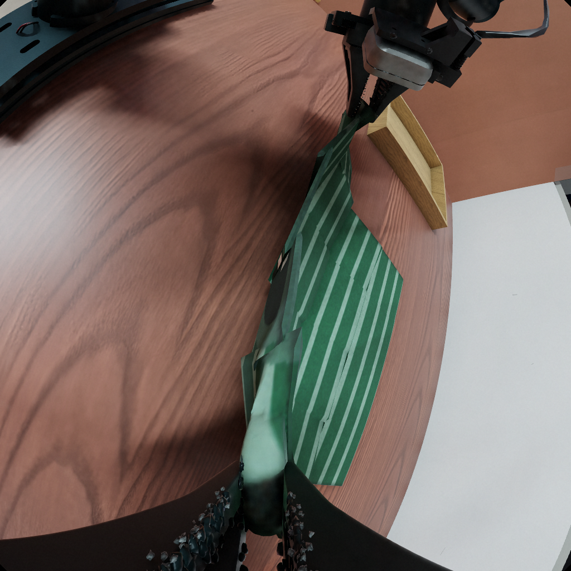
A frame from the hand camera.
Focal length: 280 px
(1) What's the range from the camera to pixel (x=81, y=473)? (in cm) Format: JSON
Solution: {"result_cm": 11.5}
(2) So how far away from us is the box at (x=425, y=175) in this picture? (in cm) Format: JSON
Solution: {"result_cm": 56.9}
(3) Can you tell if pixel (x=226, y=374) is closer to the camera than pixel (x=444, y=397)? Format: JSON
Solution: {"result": true}
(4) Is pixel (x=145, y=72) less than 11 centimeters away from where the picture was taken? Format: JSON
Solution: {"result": false}
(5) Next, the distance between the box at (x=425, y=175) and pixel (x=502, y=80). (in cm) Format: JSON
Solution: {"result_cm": 33.6}
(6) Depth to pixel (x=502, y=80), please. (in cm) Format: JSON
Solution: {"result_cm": 36.4}
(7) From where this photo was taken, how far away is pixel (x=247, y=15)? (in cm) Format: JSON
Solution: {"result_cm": 24.6}
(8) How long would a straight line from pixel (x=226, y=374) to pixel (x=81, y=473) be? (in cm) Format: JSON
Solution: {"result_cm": 13.5}
